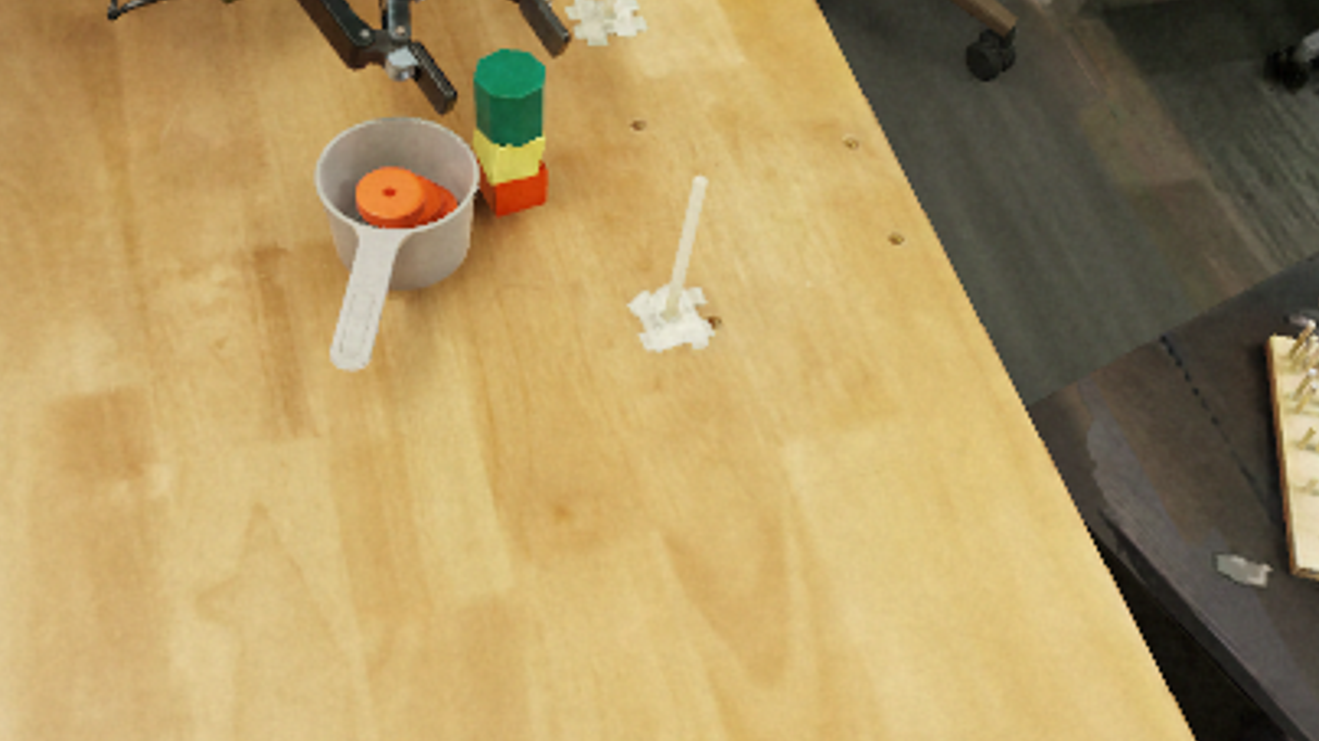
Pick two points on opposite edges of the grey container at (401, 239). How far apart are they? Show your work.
Actual size ≈ 7.2 cm
Edge pixels: (336, 246), (469, 233)
Size in pixels = √((469 − 336)² + (246 − 233)²) = 134 px
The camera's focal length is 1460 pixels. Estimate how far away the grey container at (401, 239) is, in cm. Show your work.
Distance from the camera = focal length × actual size ÷ size in pixels = 1460 × 7.2 ÷ 134 = 78.4 cm
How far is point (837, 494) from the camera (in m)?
0.765
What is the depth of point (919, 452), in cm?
78.8
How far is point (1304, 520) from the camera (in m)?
1.071
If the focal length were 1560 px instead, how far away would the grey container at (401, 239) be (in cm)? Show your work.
Distance from the camera = focal length × actual size ÷ size in pixels = 1560 × 7.2 ÷ 134 = 83.8 cm
